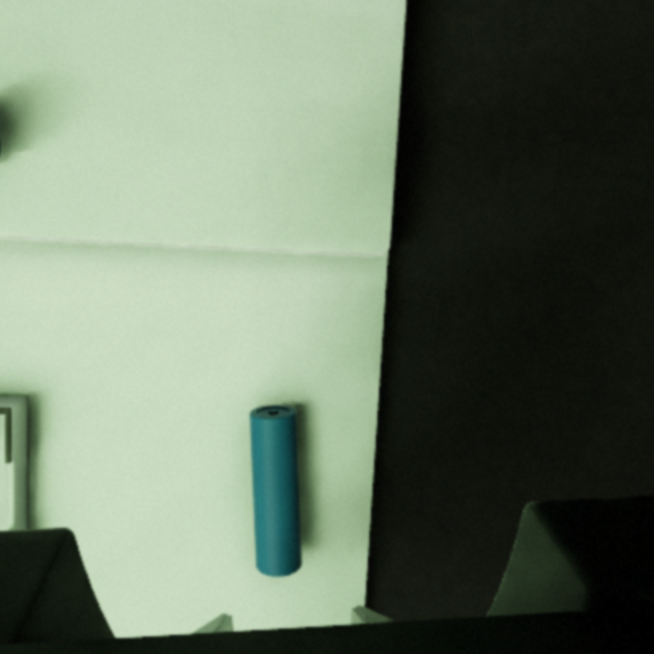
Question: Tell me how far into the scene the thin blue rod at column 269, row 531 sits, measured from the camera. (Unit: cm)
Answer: 18cm.

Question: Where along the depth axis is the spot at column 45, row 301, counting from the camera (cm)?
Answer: 18cm.

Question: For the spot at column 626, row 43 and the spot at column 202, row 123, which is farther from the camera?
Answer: The spot at column 626, row 43.

